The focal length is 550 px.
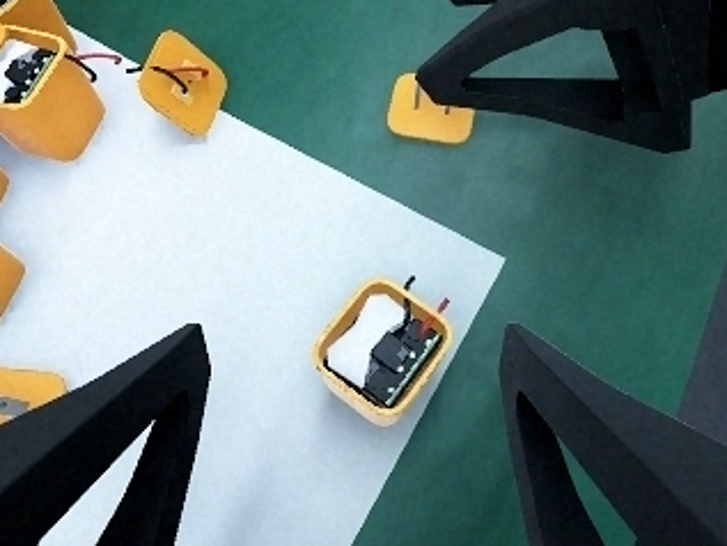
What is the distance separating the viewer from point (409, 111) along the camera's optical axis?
0.223 m

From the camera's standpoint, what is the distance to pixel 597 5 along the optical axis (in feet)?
0.394

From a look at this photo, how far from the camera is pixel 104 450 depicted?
7.7 centimetres

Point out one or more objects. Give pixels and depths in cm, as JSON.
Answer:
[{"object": "orange plug adapter", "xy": [374, 361], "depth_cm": 15.6}]

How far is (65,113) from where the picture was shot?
0.204m

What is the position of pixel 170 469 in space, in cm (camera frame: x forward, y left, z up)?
(10.1, 3.6, -3.7)

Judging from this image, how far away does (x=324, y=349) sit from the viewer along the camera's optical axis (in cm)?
15.9

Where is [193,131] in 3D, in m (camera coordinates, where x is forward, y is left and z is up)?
(0.217, 0.066, 0.055)

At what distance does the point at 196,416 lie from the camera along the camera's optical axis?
0.112 meters

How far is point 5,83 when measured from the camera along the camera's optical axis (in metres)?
0.194

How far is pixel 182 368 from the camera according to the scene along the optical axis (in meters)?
0.104
